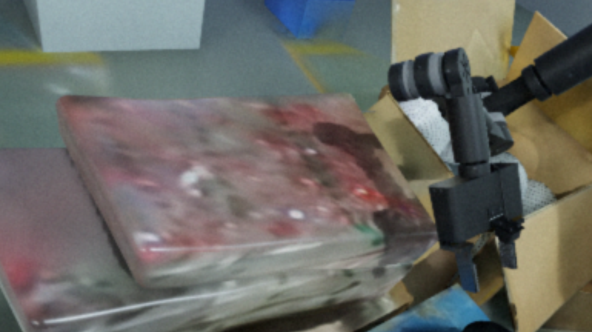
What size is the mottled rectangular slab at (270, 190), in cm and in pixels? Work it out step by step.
True span ≈ 49.6 cm
Endpoints: (90, 193), (411, 189)
Span in the image = √((411 − 90)² + (193 − 189)²) = 321 px
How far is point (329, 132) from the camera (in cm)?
81.6
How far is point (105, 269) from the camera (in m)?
0.553
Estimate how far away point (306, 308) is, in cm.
70.7
